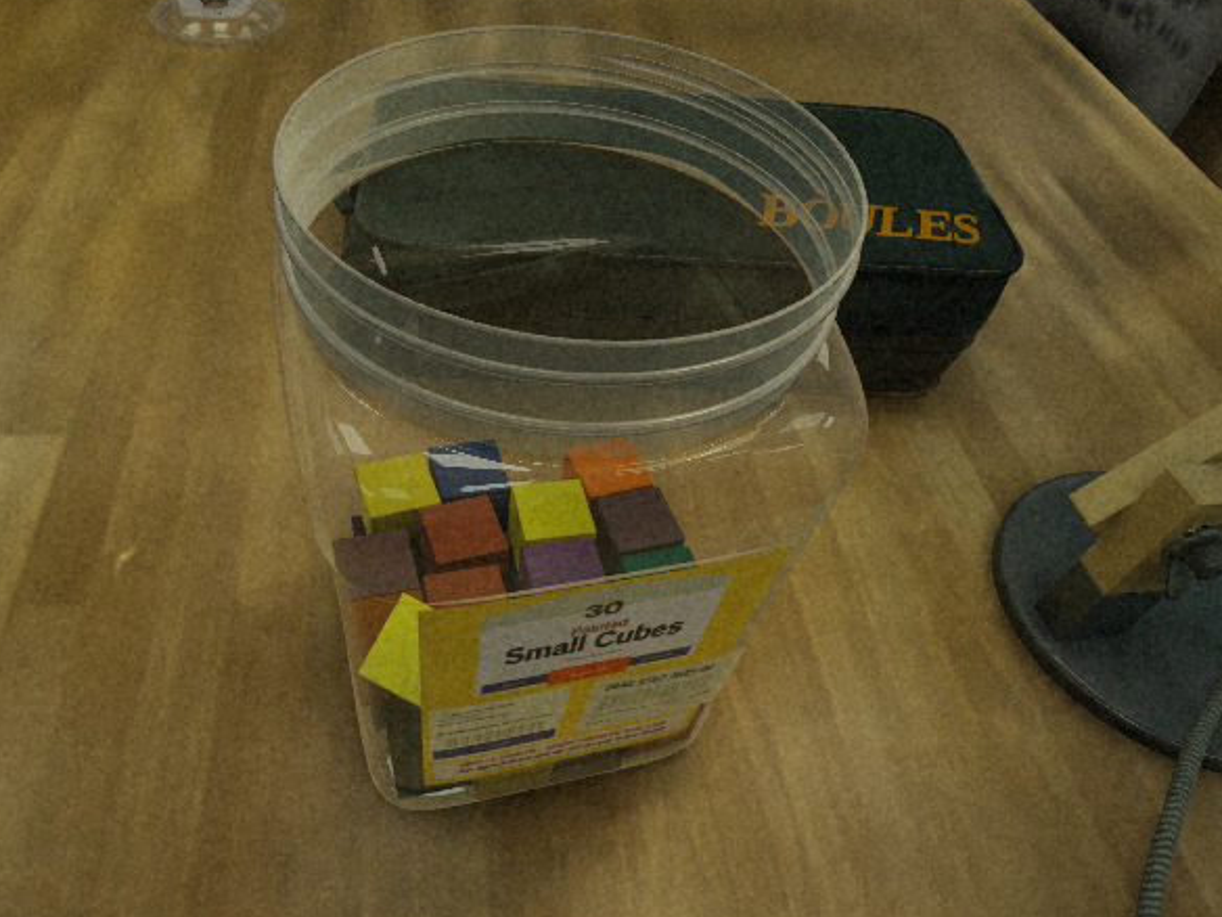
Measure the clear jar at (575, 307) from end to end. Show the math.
Physical span ~ 21.0 cm
Opposite edges: (538, 25), (637, 766)
Span in the image = sqrt((637 - 538)**2 + (766 - 25)**2) = 748 px
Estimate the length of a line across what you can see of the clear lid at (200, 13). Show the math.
Physical span ~ 9.5 cm
Opposite edges: (149, 13), (286, 13)
Span in the image = 286 - 149 = 137 px
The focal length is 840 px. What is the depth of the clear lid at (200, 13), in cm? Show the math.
Distance from the camera = focal length * physical span / span in the image = 840 * 9.5 / 137 = 58.2 cm
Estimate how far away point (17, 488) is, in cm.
34.9
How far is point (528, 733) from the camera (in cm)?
24.3
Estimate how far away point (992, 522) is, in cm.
38.0
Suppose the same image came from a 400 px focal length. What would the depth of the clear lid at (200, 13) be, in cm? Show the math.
Distance from the camera = focal length * physical span / span in the image = 400 * 9.5 / 137 = 27.7 cm
